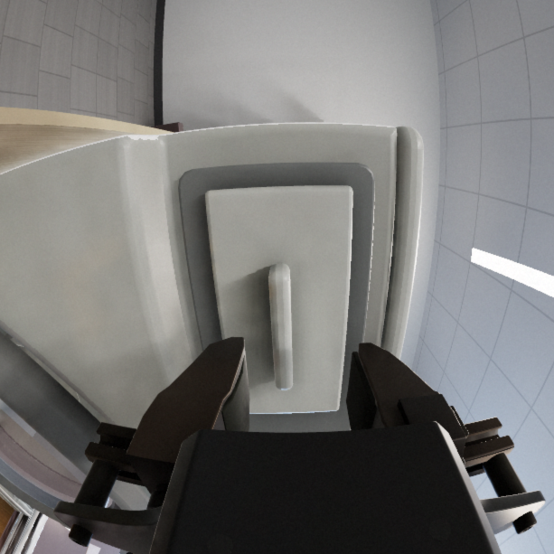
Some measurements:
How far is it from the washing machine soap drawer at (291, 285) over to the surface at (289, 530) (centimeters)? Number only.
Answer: 9.2
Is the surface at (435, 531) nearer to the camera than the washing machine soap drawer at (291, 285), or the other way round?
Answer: surface at (435, 531)
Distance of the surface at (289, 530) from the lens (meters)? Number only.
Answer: 0.016
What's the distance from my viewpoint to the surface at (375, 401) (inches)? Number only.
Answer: 2.4
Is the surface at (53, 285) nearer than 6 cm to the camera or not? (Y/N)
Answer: N
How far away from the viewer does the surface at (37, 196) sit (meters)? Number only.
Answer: 0.084
